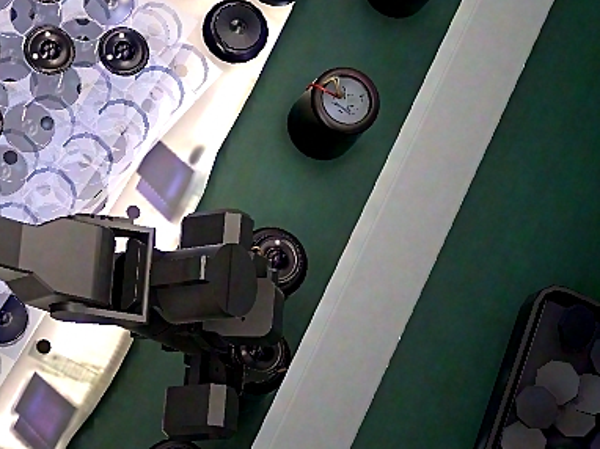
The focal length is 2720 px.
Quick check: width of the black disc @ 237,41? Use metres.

Side to side, the width of the black disc @ 237,41 is about 0.06 m.

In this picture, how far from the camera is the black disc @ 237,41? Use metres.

The black disc @ 237,41 sits 2.42 m from the camera.

